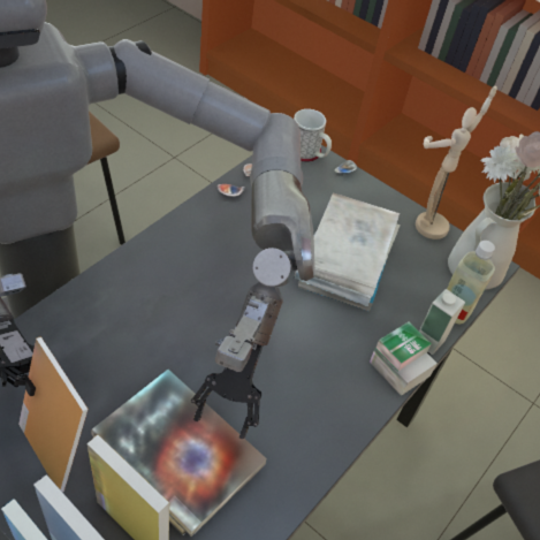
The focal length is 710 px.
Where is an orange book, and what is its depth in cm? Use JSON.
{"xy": [58, 438], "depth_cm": 110.3}
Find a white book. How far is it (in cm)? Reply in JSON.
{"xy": [337, 258], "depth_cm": 147.0}
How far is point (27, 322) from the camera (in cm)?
139.8
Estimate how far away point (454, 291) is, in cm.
143.7
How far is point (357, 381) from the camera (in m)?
1.382
